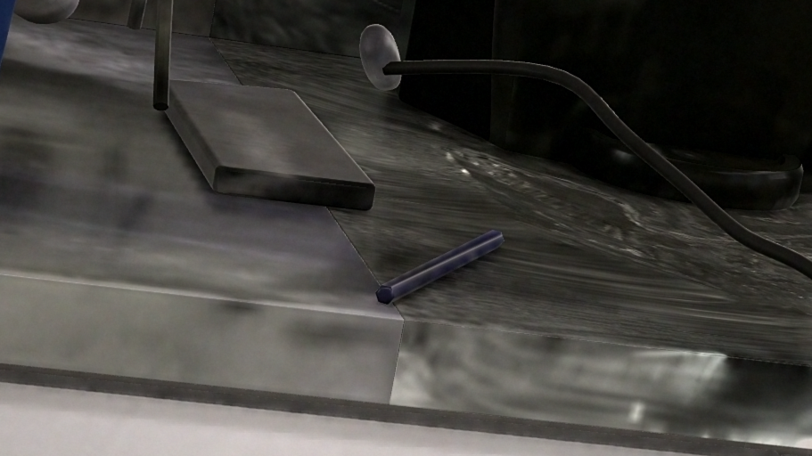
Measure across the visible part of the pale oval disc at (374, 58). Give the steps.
True size ≈ 2.2 cm
Edge pixels: (361, 62), (398, 53)
Size in pixels = √((398 − 361)² + (62 − 53)²) = 38 px
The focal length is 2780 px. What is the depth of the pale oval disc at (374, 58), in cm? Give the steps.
Distance = focal length × true size / size in pixels = 2780 × 2.2 / 38 = 160.9 cm
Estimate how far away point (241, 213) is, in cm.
130.9
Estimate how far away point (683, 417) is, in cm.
121.6
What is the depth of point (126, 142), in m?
1.413
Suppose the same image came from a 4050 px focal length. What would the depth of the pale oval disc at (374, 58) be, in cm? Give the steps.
Distance = focal length × true size / size in pixels = 4050 × 2.2 / 38 = 234.5 cm
